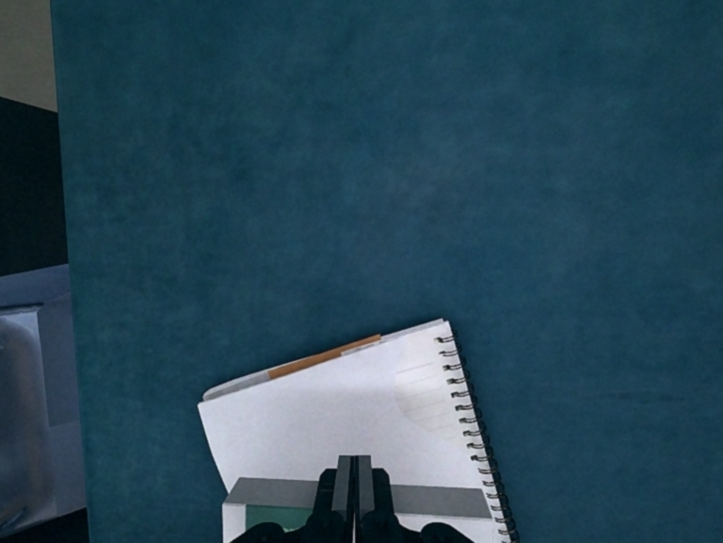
Prompt: distance from camera to pixel (199, 292) (cm)? Reply in plain English.
Response: The picture puts pixel (199, 292) at a depth of 24.3 cm.

Prompt: What distance is pixel (537, 502) from the camera at (cm)? Reply in plain English.
Response: The z-distance from the camera to pixel (537, 502) is 25.6 cm.

Prompt: What's the depth of pixel (636, 529) in this frame (cm)? Reply in plain English.
Response: Pixel (636, 529) appears at a camera distance of 25.6 cm.

Prompt: Which sits in front relative to the camera, pixel (58, 222) or pixel (175, 124)? Reply in plain English.
Response: Measured from the camera, the closer of pixel (58, 222) and pixel (175, 124) is pixel (175, 124).

